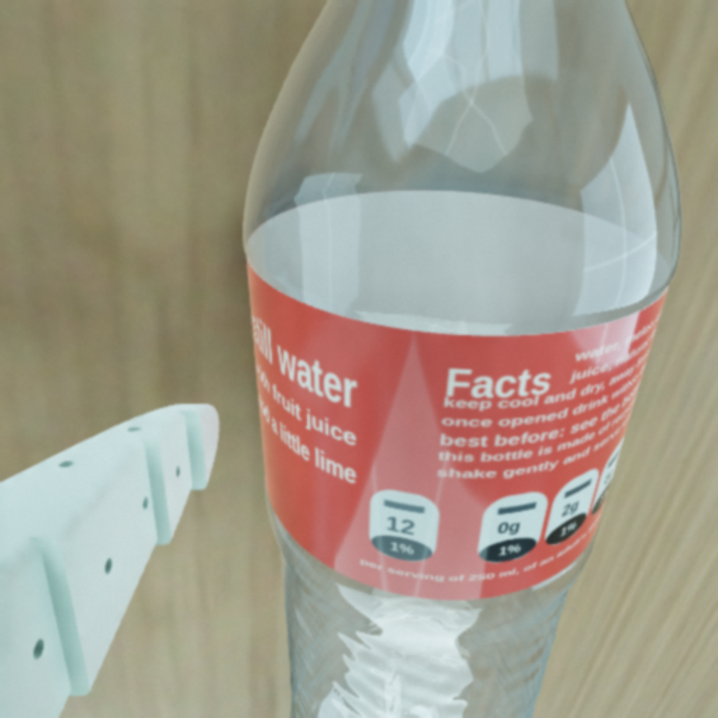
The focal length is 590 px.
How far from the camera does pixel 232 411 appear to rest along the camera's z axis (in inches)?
5.38

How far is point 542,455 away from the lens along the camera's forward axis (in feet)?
0.25

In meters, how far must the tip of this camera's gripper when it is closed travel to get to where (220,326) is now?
0.05

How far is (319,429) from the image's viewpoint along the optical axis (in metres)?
0.08

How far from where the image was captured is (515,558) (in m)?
0.09

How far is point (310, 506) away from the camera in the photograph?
9.1 cm

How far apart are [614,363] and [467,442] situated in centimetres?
2.1

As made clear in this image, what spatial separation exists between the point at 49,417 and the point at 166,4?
8.2 centimetres

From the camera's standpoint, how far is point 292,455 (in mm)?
89

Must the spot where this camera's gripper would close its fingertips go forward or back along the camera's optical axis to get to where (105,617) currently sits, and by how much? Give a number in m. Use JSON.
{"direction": "back", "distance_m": 0.032}

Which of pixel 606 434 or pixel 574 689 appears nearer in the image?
pixel 606 434

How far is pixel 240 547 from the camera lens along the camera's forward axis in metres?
0.16

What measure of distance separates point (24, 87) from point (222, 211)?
1.44 inches

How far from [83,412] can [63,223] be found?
1.61 inches

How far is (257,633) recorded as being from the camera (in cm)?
17.7

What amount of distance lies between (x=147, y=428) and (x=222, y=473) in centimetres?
7.7

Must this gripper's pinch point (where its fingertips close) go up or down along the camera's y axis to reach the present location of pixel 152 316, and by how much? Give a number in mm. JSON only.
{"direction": "up", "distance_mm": 17}

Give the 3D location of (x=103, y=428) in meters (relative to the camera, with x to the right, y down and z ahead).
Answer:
(-0.056, 0.015, 0.129)

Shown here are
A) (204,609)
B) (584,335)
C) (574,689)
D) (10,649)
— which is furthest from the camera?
(574,689)

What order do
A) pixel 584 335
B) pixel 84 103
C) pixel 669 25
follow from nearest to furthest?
1. pixel 584 335
2. pixel 84 103
3. pixel 669 25

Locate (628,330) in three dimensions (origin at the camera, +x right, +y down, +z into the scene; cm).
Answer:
(3.3, -0.4, 7.3)

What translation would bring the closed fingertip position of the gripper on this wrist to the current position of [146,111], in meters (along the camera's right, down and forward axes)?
(-0.032, -0.051, 0.013)

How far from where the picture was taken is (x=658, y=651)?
25.7 cm

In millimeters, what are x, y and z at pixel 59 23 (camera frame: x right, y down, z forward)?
(-47, -53, 93)

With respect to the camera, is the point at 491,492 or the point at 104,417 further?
the point at 104,417

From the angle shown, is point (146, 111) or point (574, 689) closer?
point (146, 111)

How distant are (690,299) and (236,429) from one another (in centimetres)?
12.5
